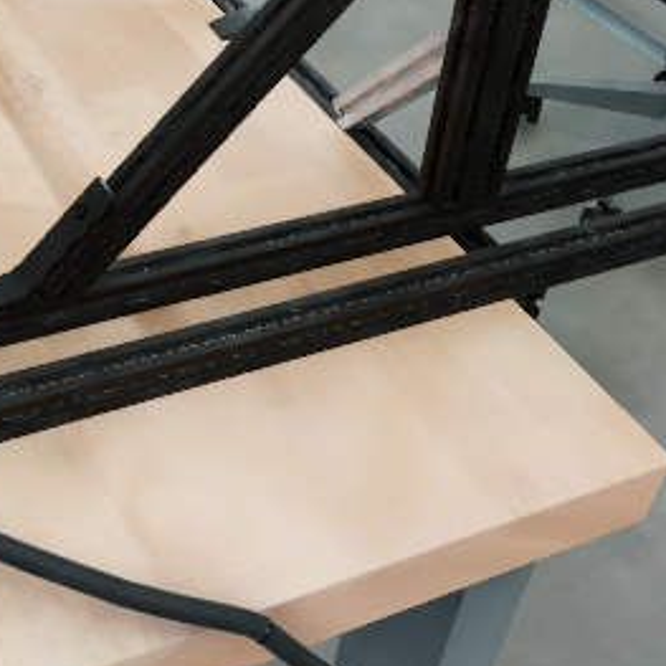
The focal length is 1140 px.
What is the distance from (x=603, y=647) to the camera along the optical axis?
1.451 m

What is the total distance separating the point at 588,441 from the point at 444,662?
0.139 m

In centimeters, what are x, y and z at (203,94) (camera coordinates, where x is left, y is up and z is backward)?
(5.6, 10.3, -49.2)

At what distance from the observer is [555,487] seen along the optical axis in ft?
1.592

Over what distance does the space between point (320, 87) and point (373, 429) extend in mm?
304

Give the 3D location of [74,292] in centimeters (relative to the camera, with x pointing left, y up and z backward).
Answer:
(11.7, 1.8, -50.5)

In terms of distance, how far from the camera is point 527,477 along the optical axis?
487 millimetres

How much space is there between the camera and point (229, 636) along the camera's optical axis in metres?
0.418

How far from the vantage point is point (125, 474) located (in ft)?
1.499

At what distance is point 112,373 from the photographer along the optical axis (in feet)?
1.548

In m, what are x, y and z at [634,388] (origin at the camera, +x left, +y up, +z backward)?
(-0.462, -0.087, -1.831)

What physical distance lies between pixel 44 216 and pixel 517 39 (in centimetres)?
25.0

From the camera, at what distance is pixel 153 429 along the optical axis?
1.569 feet

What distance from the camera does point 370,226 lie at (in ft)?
1.896

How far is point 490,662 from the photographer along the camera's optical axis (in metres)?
0.593
